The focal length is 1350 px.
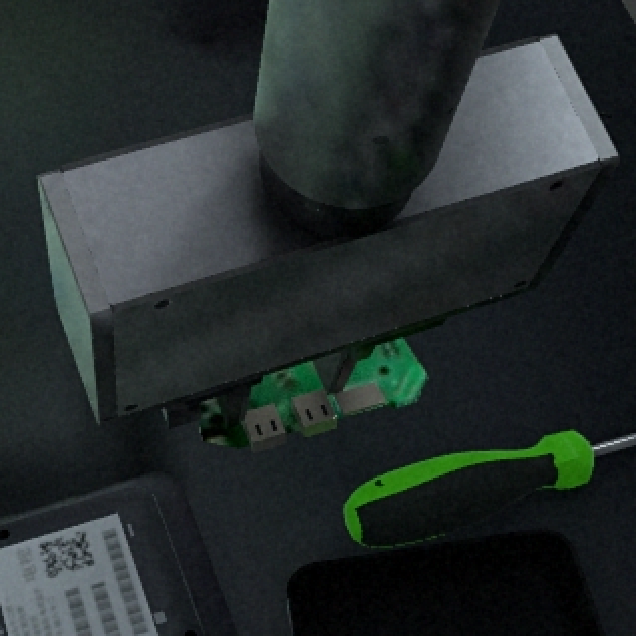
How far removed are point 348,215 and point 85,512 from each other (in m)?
0.230

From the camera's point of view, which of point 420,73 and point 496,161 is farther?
point 496,161

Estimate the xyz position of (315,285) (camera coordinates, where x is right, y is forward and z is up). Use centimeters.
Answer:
(-0.1, 37.0, 0.9)

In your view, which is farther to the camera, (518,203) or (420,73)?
(518,203)

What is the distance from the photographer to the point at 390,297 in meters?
0.401

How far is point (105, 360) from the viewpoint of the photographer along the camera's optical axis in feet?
1.183

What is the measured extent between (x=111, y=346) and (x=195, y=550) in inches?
7.33

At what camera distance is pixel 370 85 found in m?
0.284

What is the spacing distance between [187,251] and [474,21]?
105 mm

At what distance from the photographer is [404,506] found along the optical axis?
0.507 metres

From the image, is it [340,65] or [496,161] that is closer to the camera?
[340,65]

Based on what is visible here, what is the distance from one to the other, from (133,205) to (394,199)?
6.8cm

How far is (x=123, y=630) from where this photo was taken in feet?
1.591

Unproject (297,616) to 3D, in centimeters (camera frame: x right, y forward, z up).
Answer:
(-0.8, 50.2, -11.3)

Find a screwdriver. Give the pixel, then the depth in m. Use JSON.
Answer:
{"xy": [380, 508], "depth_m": 0.506}

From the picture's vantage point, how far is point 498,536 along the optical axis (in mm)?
507

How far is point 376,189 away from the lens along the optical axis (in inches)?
12.77

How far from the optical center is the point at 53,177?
34.8 cm
